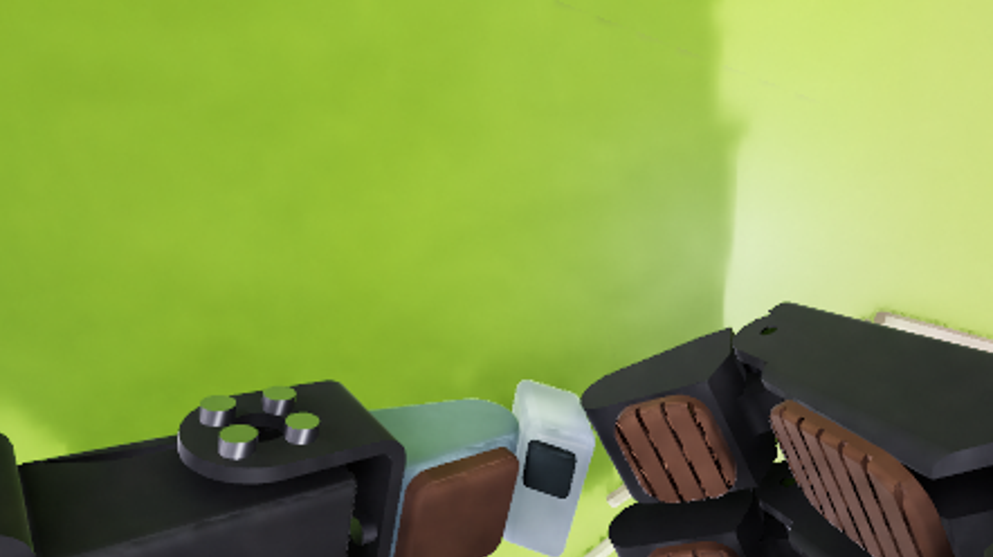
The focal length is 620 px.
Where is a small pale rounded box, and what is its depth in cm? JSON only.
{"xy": [551, 421], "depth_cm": 9.5}
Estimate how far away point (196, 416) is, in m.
0.07
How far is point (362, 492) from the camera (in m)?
0.08
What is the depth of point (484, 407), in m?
0.10
